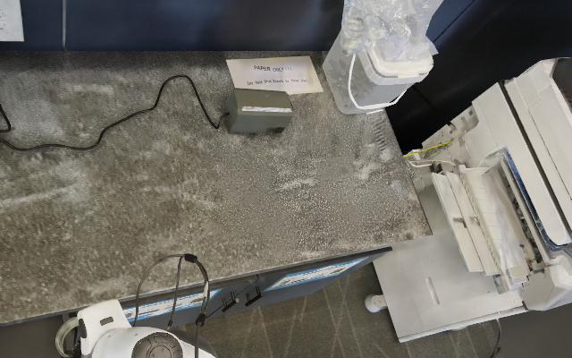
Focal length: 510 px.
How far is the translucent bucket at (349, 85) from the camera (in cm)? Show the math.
True size ≈ 24.8 cm
Edges: (323, 62), (399, 99)
Apparent size = √((399 − 323)² + (99 − 62)²) = 85 px
Distance from the camera = focal length × true size / apparent size = 510 × 24.8 / 85 = 148.8 cm
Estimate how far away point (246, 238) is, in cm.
123.8
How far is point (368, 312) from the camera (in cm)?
224.7
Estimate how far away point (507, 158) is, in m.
1.59
